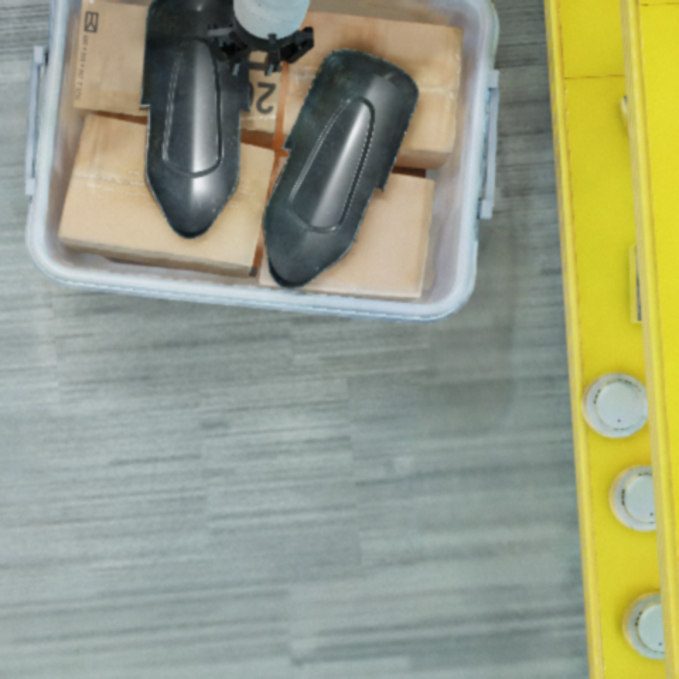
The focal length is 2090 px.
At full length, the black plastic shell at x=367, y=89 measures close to one foot.
